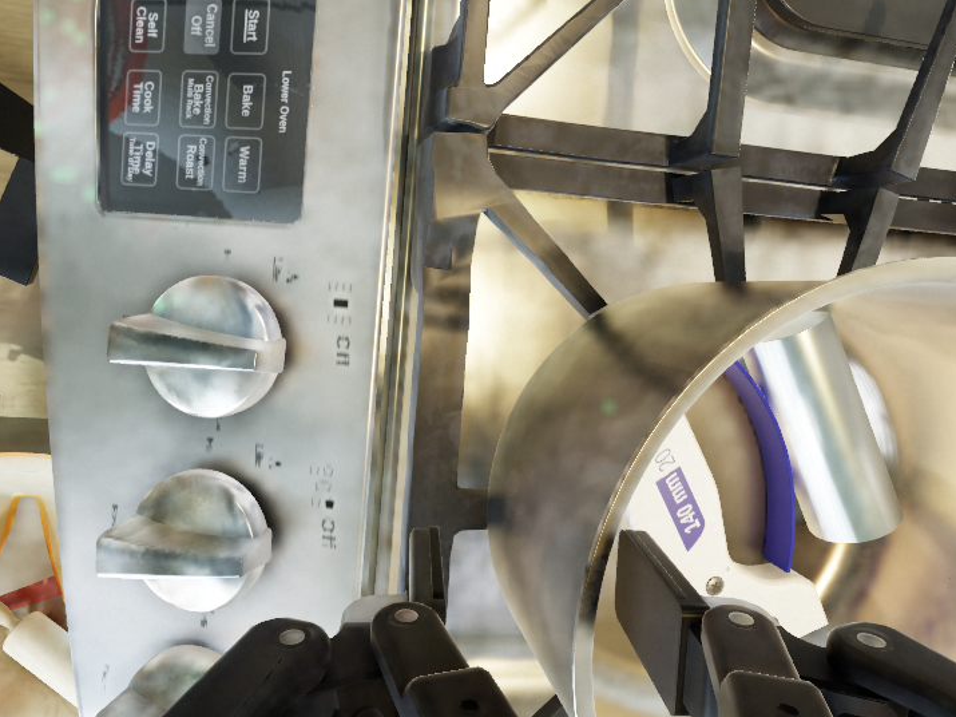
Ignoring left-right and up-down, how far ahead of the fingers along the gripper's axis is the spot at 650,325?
~1.4in
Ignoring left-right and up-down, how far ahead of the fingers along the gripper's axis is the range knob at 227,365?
~2.6in
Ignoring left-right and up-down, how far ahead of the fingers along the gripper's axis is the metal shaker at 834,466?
~2.7in
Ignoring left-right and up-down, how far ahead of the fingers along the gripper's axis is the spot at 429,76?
~4.0in
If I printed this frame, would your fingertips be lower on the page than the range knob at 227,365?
Yes
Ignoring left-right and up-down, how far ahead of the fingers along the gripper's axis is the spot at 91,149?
~4.5in
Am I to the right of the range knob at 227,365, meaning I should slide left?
Yes
